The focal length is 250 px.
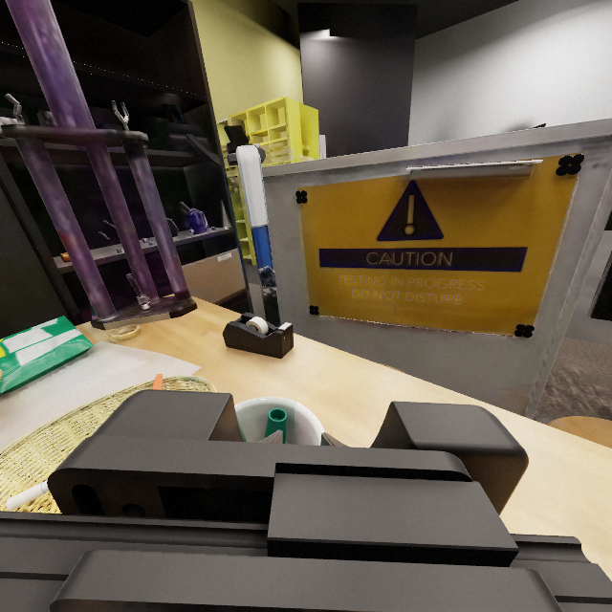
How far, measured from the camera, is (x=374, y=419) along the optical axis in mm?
335

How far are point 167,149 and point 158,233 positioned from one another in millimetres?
943

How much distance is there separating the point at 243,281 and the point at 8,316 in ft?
3.51

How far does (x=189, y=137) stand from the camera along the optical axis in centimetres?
126.8

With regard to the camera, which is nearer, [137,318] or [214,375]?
[214,375]

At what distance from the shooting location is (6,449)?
262 millimetres

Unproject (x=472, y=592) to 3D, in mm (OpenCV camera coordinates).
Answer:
(16, 28, 25)

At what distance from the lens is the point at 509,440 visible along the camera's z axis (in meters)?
0.04

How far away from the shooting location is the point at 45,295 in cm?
95.4

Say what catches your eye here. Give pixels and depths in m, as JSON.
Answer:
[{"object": "green packet", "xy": [40, 358], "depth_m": 0.478}, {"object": "black tape dispenser", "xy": [279, 340], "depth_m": 0.454}]

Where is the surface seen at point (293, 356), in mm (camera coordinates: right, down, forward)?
(-25, 96, 481)

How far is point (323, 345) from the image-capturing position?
505mm

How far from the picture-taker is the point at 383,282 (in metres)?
1.09

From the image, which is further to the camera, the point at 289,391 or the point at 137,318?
the point at 137,318

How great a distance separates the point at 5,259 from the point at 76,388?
80.9 cm

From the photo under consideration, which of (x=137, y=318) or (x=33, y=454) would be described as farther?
(x=137, y=318)

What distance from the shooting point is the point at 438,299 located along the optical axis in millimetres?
1024

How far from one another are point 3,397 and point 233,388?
41.0cm
